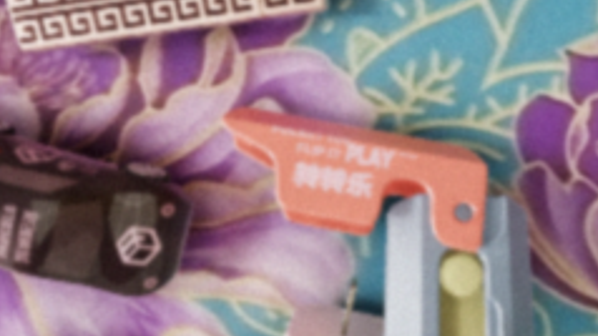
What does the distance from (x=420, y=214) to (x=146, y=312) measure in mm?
96

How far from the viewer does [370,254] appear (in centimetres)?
16.0

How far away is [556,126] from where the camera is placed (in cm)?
14.2

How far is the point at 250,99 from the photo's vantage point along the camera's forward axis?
0.506 feet

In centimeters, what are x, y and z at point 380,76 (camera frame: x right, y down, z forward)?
(2.4, -2.6, 14.6)

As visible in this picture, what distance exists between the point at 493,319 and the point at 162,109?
108 mm

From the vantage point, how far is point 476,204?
127mm

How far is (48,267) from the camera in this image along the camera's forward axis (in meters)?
0.142

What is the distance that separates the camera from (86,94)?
0.164 metres

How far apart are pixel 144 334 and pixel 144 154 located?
0.190 feet

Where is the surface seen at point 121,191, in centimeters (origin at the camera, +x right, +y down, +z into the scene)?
(-4.4, 0.6, 14.3)

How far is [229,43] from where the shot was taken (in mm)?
152

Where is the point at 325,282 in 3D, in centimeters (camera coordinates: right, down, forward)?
(0.9, 3.5, 16.4)

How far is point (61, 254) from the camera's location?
14.2 cm

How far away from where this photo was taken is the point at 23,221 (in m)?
0.138
